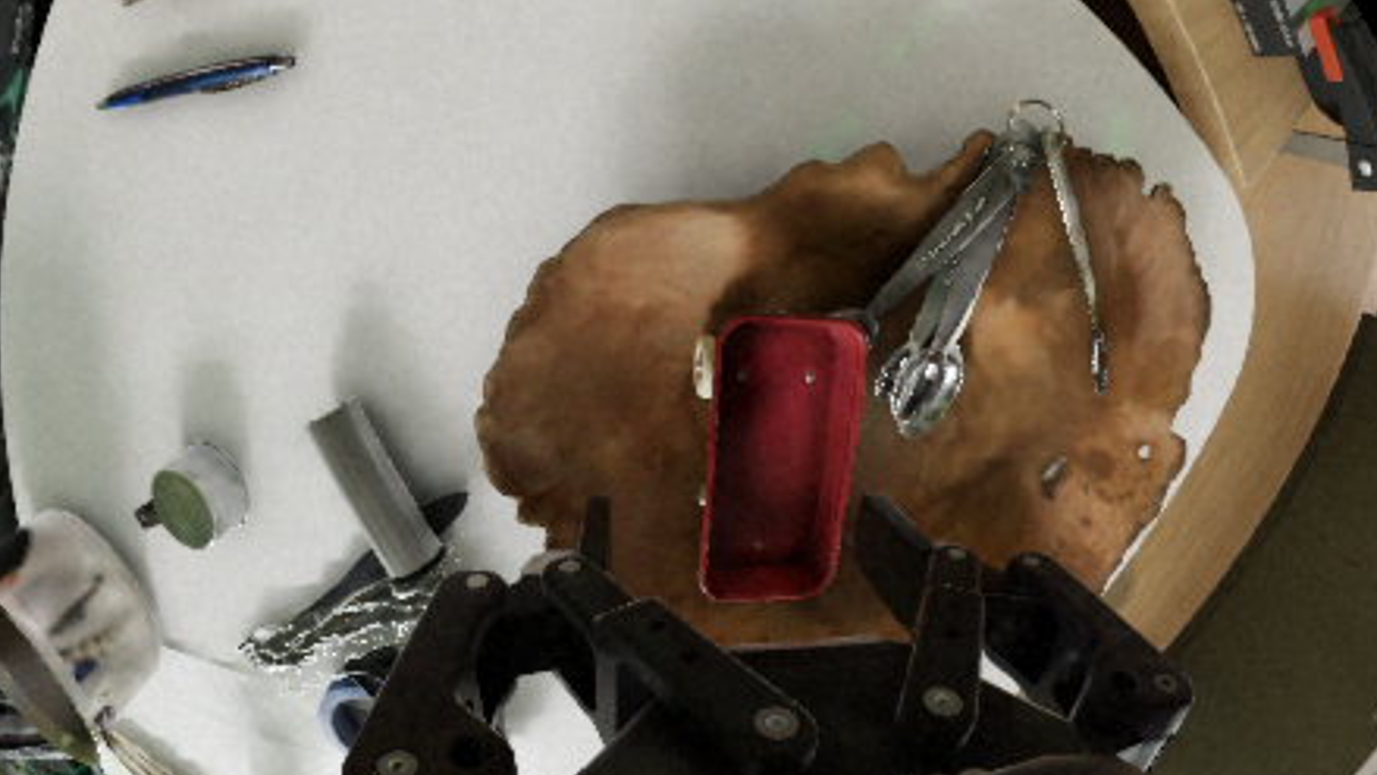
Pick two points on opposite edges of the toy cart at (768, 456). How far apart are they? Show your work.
Actual size ≈ 5.0 cm
Opposite edges: (708, 456), (856, 456)
Size in pixels = 856 − 708 = 148 px
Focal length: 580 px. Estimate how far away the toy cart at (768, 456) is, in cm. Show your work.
Distance from the camera = focal length × actual size ÷ size in pixels = 580 × 5.0 ÷ 148 = 19.6 cm
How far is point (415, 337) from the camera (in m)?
0.228
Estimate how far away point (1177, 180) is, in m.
0.182
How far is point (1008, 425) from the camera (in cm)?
22.5
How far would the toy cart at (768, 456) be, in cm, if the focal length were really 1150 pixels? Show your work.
Distance from the camera = focal length × actual size ÷ size in pixels = 1150 × 5.0 ÷ 148 = 38.9 cm
